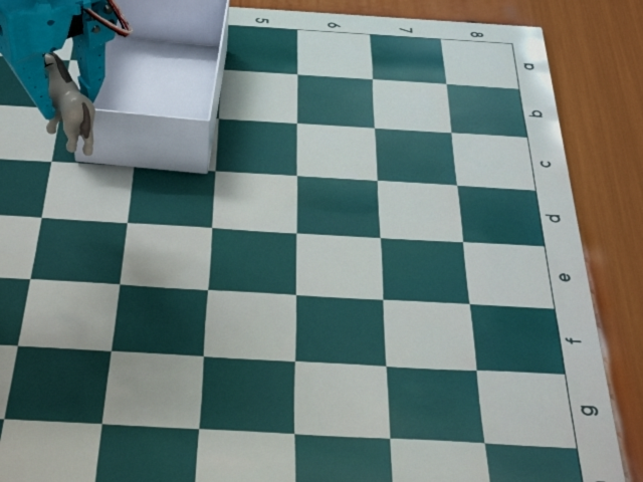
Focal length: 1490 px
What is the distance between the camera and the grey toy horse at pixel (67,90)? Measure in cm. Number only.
93

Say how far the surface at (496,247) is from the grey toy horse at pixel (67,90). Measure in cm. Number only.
31

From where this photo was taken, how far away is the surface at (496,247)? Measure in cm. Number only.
102

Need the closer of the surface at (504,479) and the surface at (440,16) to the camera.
surface at (504,479)

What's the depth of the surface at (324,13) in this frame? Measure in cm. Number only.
119

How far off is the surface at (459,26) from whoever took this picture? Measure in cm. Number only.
120

